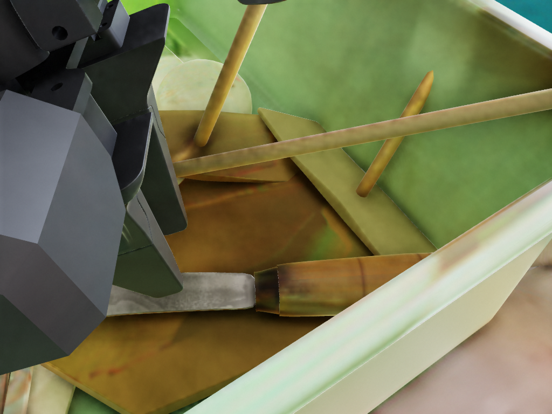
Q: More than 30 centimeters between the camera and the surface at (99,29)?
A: Nope
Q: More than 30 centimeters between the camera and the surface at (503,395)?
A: Nope
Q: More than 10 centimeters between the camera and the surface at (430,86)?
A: Yep
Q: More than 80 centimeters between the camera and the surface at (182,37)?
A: Nope
